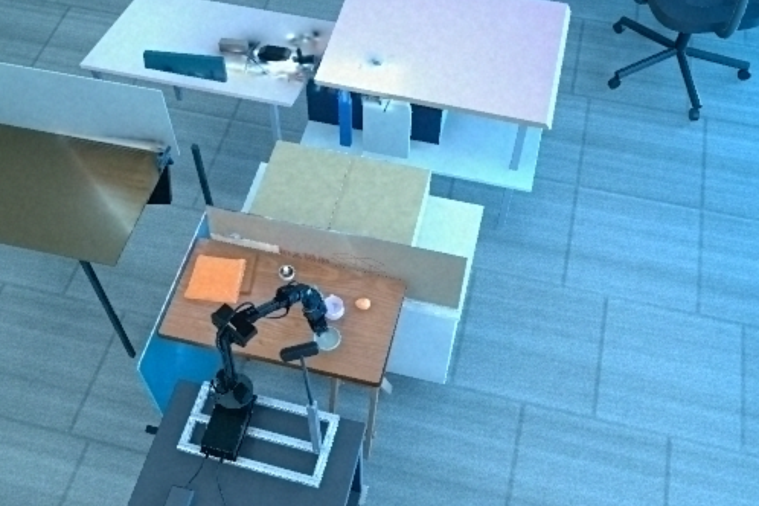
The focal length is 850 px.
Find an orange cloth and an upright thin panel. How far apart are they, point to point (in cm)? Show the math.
Orange cloth: pixel (206, 281), depth ≈ 245.3 cm
Upright thin panel: pixel (267, 233), depth ≈ 244.4 cm
Offset in the image plane ≈ 22.2 cm
Depth offset = 245.3 - 244.4 = 0.9 cm
Total distance = sqrt(offset in the image plane^2 + depth offset^2) = sqrt(22.2^2 + 0.9^2) = 22.2 cm
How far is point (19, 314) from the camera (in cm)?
320.2
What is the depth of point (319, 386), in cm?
303.0
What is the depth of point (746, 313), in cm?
317.7
